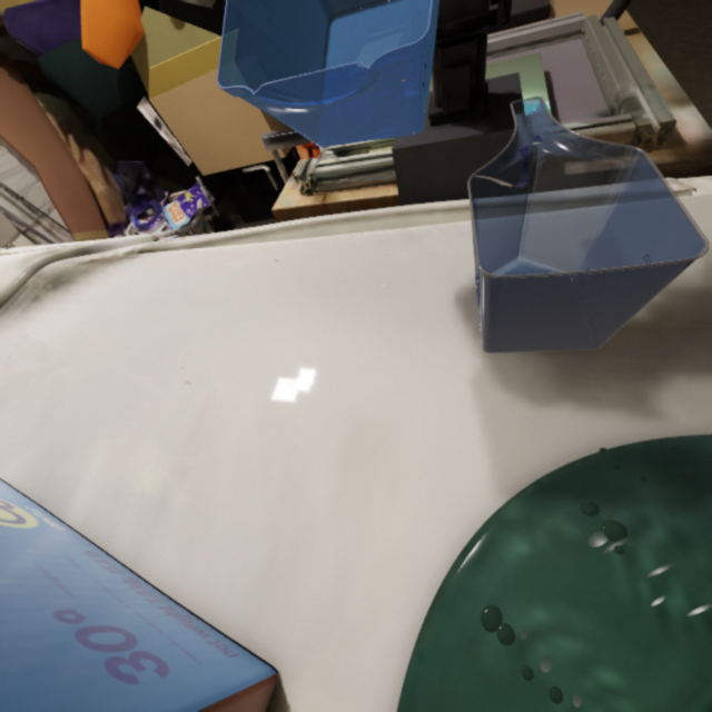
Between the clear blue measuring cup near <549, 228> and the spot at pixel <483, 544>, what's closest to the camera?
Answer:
spot at pixel <483, 544>
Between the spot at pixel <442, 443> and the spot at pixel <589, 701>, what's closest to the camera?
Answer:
spot at pixel <589, 701>
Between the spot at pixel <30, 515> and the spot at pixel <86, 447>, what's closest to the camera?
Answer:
spot at pixel <30, 515>
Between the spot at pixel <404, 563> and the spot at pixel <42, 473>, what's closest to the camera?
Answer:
spot at pixel <404, 563>
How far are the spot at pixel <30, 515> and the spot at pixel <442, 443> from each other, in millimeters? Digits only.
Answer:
202
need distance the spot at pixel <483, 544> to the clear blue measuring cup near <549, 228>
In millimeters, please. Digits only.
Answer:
156
